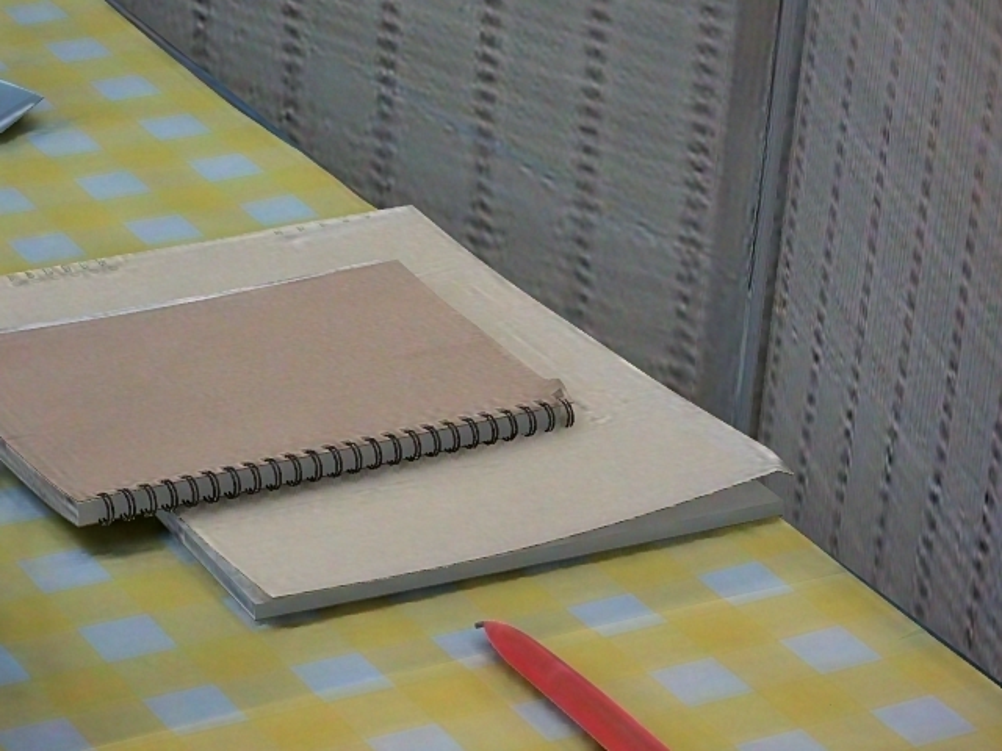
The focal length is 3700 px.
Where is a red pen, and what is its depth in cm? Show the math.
Position in the image: (575, 704)
Edge pixels: (557, 705), (582, 676)
Size in the image = √((582 − 557)² + (705 − 676)²) = 38 px
Physical size ≈ 1.3 cm
Distance = focal length × physical size ÷ size in the image = 3700 × 1.3 ÷ 38 = 126.6 cm
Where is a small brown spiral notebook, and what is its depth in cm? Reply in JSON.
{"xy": [215, 371], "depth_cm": 145.0}
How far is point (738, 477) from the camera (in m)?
1.39
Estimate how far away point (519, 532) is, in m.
1.36
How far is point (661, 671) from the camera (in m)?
1.29
